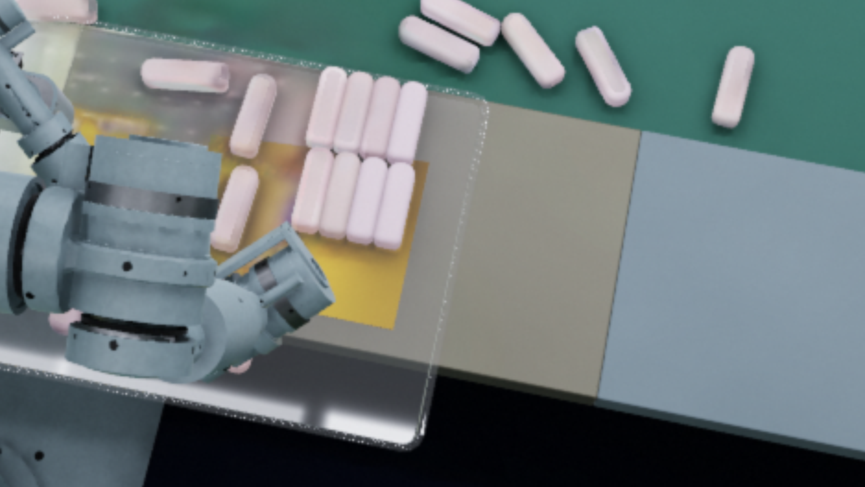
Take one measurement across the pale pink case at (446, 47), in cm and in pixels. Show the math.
True size ≈ 9.7 cm
Endpoints: (400, 24), (475, 62)
Size in pixels = √((475 - 400)² + (62 - 24)²) = 84 px
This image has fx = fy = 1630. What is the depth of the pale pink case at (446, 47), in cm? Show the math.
Distance from the camera = focal length × true size / size in pixels = 1630 × 9.7 / 84 = 188.2 cm
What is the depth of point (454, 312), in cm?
174.6
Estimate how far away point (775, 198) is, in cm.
179.5
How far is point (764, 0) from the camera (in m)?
1.89
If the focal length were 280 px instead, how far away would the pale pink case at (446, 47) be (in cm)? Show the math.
Distance from the camera = focal length × true size / size in pixels = 280 × 9.7 / 84 = 32.3 cm
